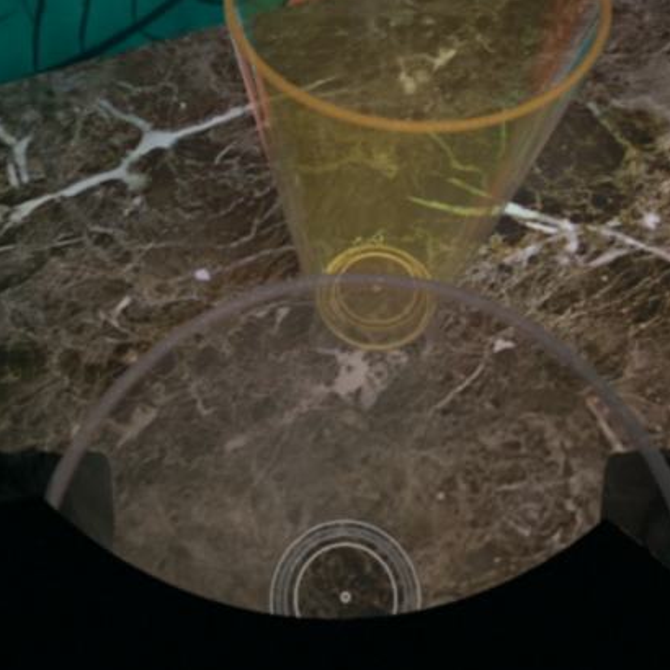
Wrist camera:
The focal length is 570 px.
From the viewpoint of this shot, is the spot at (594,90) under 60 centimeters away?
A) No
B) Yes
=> B) Yes
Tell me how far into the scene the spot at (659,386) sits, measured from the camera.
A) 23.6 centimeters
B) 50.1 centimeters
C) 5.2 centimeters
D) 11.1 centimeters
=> A) 23.6 centimeters
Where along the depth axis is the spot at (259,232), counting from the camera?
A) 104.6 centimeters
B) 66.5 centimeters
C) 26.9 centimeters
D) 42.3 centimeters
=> C) 26.9 centimeters
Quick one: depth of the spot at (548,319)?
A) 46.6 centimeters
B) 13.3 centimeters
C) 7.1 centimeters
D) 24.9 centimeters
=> D) 24.9 centimeters
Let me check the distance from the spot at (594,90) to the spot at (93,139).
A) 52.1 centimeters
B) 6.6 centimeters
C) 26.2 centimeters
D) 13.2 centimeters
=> C) 26.2 centimeters
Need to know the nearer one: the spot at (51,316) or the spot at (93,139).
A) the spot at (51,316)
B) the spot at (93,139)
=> A) the spot at (51,316)
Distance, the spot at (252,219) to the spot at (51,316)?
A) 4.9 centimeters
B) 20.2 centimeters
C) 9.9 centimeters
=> C) 9.9 centimeters
